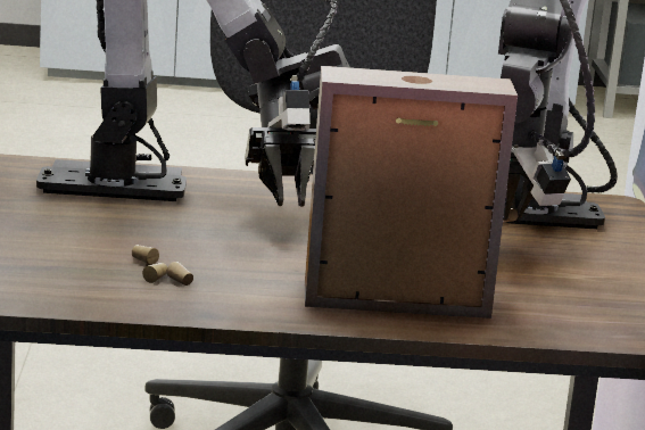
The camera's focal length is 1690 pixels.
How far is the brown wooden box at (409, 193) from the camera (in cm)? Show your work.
Physical size ≈ 28.1 cm
Opposite edges: (401, 312), (419, 72)
Size in the image = sqrt((419 - 401)^2 + (312 - 72)^2) = 241 px
Depth = focal length * physical size / size in the image = 1690 * 28.1 / 241 = 197.0 cm
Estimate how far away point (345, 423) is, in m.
3.391
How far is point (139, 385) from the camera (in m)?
3.484
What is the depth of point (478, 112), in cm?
191.3
